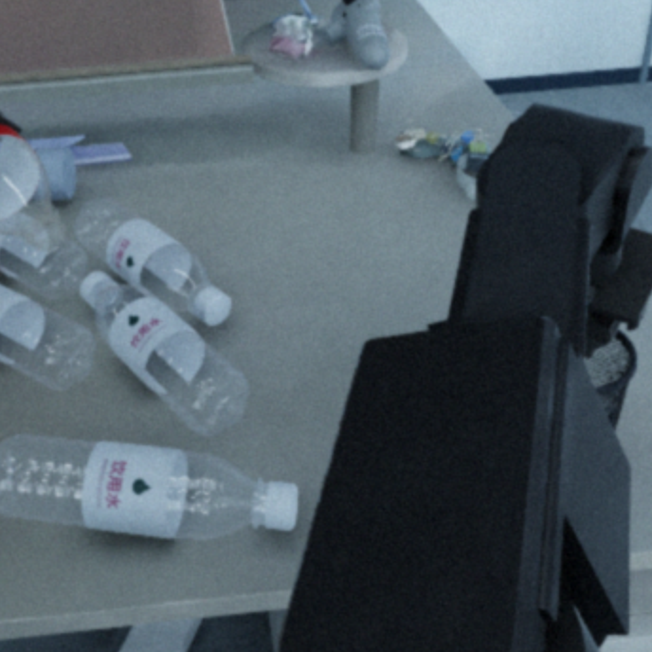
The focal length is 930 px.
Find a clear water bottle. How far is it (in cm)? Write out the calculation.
Position in the image: (78, 469)
Opposite edges: (123, 532), (132, 443)
Size in pixels = √((132 - 123)² + (532 - 443)²) = 89 px
Actual size ≈ 5.8 cm
Distance = focal length × actual size / size in pixels = 930 × 5.8 / 89 = 60.6 cm
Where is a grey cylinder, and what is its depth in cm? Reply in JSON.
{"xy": [364, 44], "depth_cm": 98.1}
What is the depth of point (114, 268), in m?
0.90
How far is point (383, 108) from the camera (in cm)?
121.8
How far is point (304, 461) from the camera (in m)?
0.70
